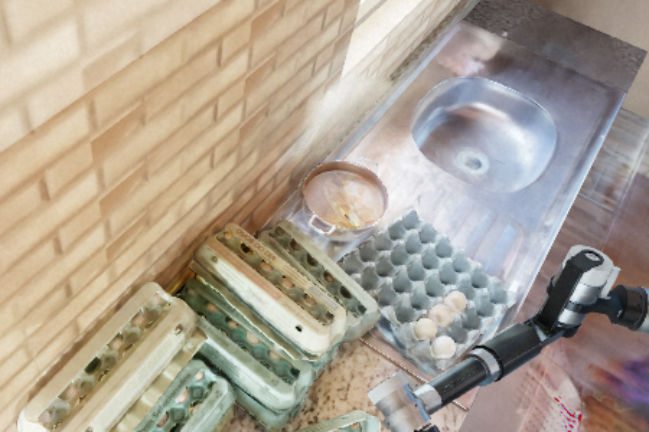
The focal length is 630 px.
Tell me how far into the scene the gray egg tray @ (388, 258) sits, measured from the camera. 4.5 feet
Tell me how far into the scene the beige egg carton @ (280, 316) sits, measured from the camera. 3.5 feet
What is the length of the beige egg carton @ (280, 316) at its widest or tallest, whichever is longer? 1.0 feet
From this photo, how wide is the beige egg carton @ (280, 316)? 0.4 feet
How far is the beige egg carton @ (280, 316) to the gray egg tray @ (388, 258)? 1.3 feet
